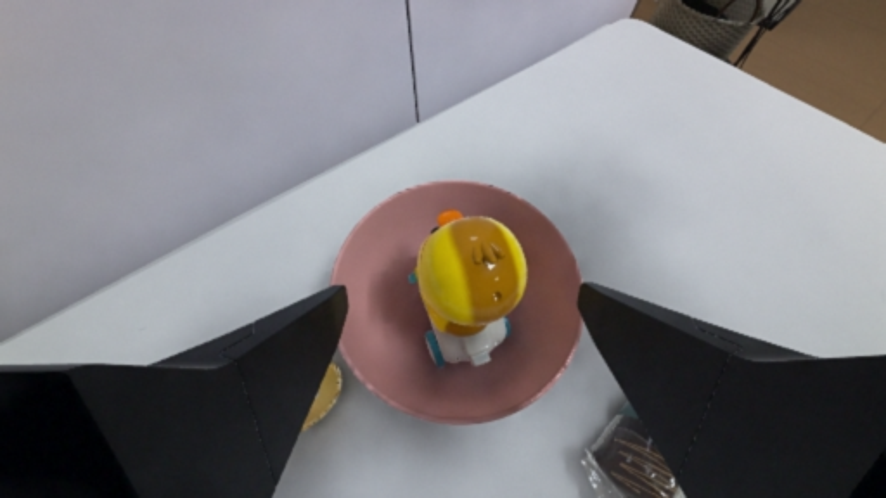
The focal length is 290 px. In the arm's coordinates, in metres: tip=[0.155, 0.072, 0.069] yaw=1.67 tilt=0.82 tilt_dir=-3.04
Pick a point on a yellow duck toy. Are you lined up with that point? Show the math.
Yellow duck toy: at (469, 289)
Where the gripper would land if lowered straight down: (461, 306)
Gap right in the picture ≈ 0.002 m
Gap up in the picture ≈ 0.005 m
Picture right, in the arm's axes = (cos(yaw), sin(yaw)) = (cos(1.67), sin(1.67)) = (-0.099, 0.995)
Picture up, in the arm's axes = (-sin(yaw), cos(yaw)) = (-0.995, -0.099)
Move = gap right × picture right + gap up × picture up = 0.002 × (-0.099, 0.995) + 0.005 × (-0.995, -0.099) = (-0.005, 0.001) m
New position = tip + move = (0.155, 0.072) + (-0.005, 0.001) = (0.150, 0.073) m
Distance to move = √((-0.005)² + 0.001²) = 0.005 m
Lined up (within 0.02 m)? 0.005 < 0.02, so yes
